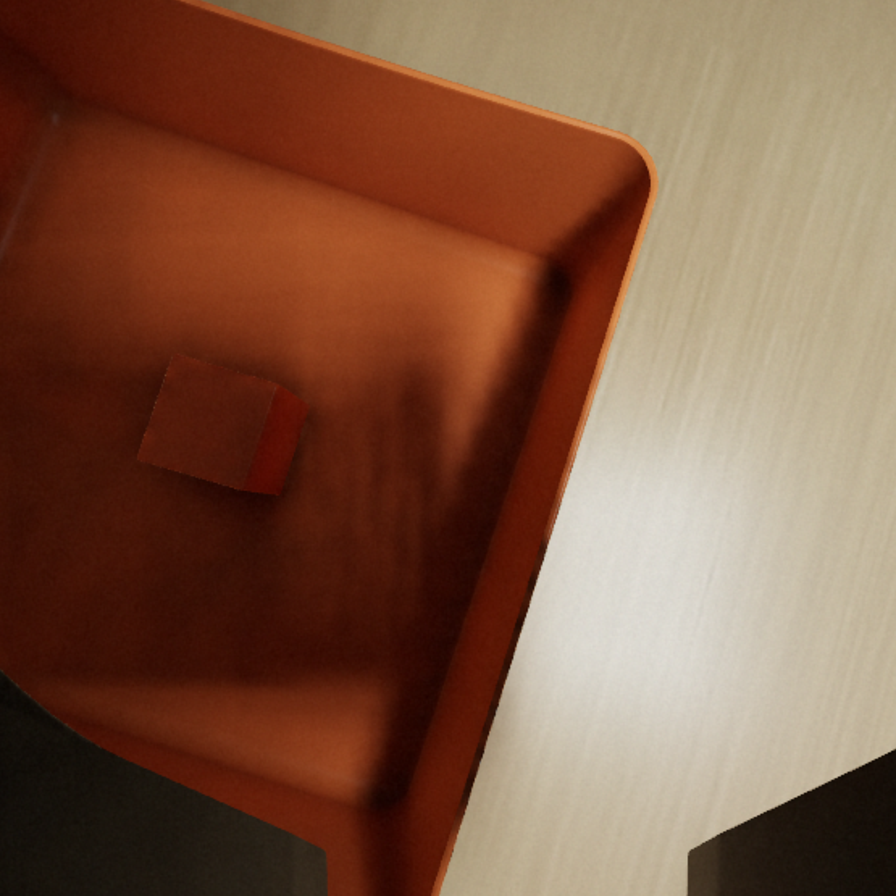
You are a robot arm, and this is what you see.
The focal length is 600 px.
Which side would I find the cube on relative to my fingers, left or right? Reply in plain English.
Going by the photo, left.
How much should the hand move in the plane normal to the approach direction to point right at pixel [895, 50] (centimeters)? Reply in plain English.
It needs 13.5 cm right and 20.6 cm up.
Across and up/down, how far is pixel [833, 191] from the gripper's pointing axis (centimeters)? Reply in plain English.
Go 11.1 cm right and 15.5 cm up.
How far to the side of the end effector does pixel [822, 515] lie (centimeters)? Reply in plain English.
That's 10.3 cm right.
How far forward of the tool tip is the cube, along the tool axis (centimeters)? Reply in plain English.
About 6.7 cm, forward only.
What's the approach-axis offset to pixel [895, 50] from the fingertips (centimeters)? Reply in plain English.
Still 13.0 cm.
